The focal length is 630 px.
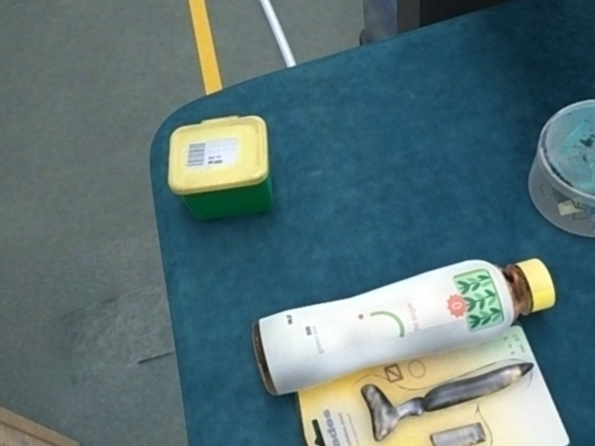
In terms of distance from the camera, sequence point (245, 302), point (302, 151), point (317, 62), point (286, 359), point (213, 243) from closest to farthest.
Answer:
point (286, 359), point (245, 302), point (213, 243), point (302, 151), point (317, 62)

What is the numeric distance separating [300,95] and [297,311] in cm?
27.5

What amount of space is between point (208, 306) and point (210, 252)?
5.5cm

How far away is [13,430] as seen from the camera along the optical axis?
107.3cm

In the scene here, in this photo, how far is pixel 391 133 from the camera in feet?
2.078

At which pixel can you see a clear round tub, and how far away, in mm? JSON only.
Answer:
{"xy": [540, 190], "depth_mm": 545}

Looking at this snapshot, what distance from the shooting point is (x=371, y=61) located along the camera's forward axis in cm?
68.6

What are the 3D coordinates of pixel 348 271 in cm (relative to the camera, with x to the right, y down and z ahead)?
(4.5, 4.3, 56.3)

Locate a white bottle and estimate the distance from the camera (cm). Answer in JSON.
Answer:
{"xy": [376, 316], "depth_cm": 47.4}

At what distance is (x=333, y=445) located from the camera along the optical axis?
48.4 cm

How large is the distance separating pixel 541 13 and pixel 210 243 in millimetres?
429

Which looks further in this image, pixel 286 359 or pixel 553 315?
pixel 553 315

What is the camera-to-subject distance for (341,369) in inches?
18.81

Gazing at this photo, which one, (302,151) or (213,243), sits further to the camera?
(302,151)

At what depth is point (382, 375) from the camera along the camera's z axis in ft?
1.661

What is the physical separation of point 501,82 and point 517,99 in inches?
1.05

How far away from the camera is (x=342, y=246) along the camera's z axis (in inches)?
22.70

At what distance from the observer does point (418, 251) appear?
563 millimetres

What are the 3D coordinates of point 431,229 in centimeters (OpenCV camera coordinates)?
(12.1, 0.6, 57.2)
